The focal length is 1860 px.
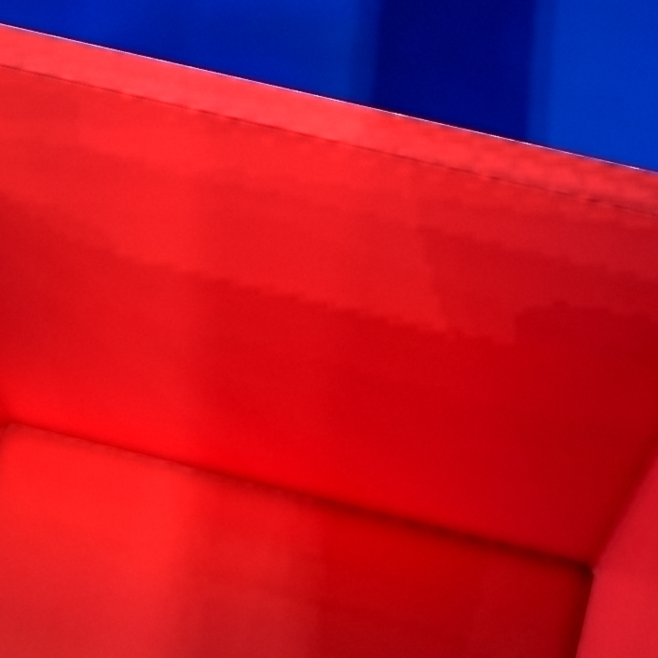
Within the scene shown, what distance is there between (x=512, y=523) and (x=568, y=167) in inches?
10.34

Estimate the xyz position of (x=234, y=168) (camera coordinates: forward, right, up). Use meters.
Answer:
(0.506, -0.026, 0.043)

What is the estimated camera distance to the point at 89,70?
19.18 inches

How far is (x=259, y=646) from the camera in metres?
0.722

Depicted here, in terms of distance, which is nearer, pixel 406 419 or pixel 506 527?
pixel 406 419

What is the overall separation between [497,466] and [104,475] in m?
0.175

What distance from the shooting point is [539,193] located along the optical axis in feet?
1.552

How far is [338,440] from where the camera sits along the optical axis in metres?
0.677

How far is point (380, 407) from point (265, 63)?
243 mm

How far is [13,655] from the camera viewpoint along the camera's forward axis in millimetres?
725

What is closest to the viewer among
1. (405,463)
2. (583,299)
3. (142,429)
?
(583,299)

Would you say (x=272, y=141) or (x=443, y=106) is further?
(x=443, y=106)

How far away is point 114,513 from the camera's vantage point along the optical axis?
0.743 metres

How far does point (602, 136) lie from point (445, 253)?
0.309m

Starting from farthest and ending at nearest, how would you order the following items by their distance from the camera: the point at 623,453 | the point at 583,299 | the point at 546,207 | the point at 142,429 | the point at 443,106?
the point at 443,106, the point at 142,429, the point at 623,453, the point at 583,299, the point at 546,207

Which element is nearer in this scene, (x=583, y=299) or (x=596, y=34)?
(x=583, y=299)

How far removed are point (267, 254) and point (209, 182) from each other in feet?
0.133

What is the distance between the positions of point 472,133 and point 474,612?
0.968ft

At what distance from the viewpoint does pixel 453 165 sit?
0.474m

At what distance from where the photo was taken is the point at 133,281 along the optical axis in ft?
1.953

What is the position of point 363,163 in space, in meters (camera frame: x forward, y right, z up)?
(0.484, 0.009, 0.043)

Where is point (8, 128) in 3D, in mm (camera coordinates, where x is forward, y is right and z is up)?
(521, -89, 56)

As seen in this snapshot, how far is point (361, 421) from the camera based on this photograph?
0.653 metres
